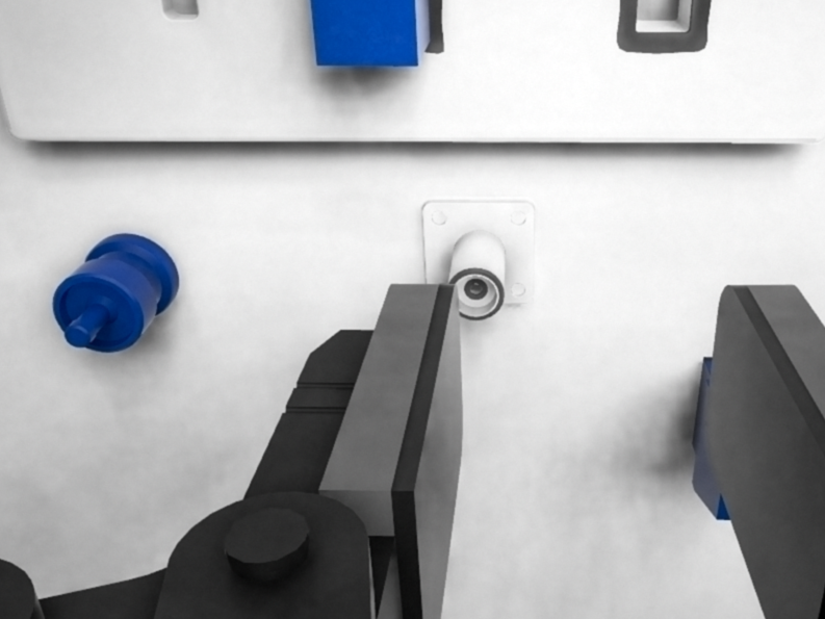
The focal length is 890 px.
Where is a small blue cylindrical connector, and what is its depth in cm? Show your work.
Location: (126, 264)
Opposite edges: (82, 264), (148, 326)
Span in pixels = √((148 − 82)² + (326 − 264)²) = 91 px
Actual span ≈ 1.3 cm
Depth = focal length × actual span / span in pixels = 890 × 1.3 / 91 = 12.7 cm
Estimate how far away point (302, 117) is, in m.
0.125
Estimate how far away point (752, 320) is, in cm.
8.4
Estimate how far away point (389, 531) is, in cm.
6.3
